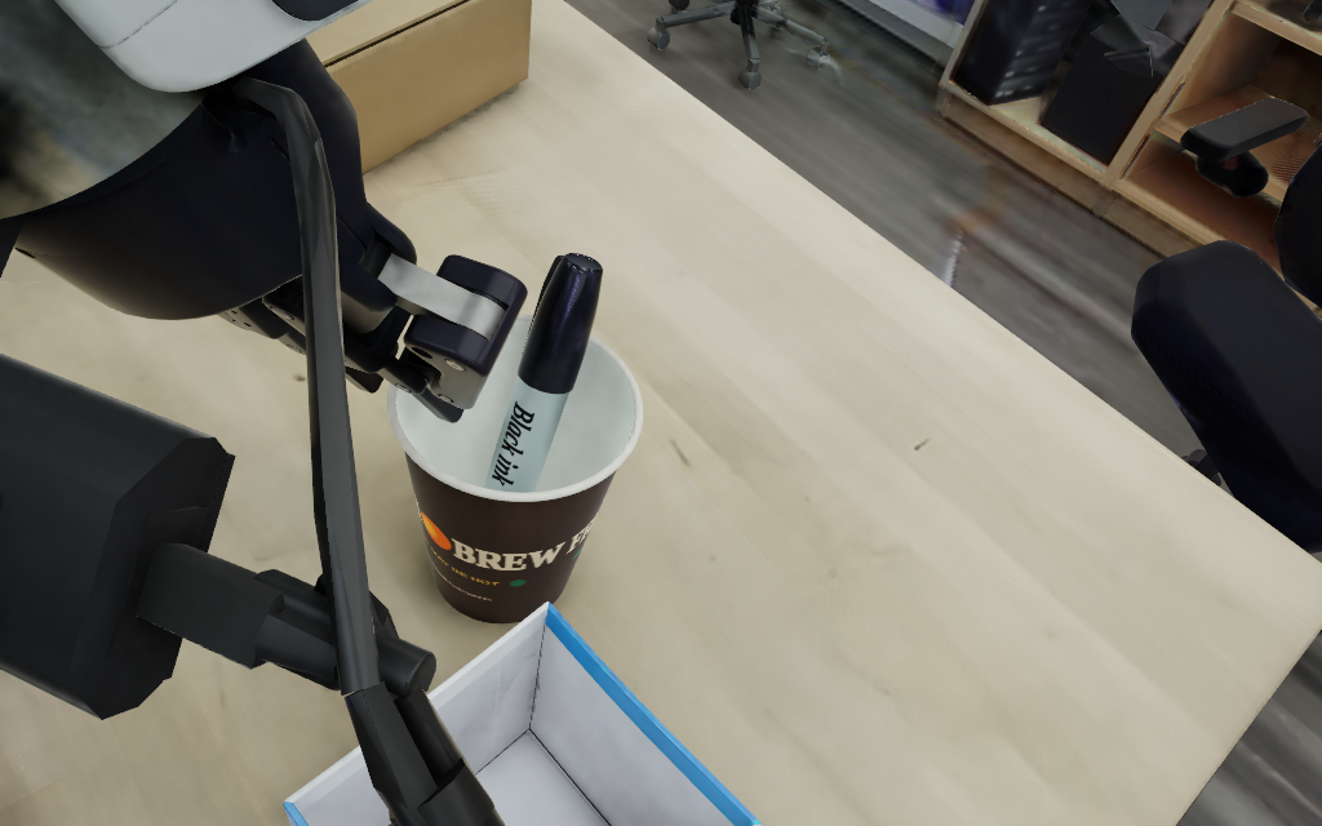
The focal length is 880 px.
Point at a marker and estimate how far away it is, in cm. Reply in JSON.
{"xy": [514, 440], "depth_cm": 34.1}
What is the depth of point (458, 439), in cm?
36.9
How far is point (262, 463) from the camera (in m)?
0.403
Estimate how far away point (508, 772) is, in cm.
32.7
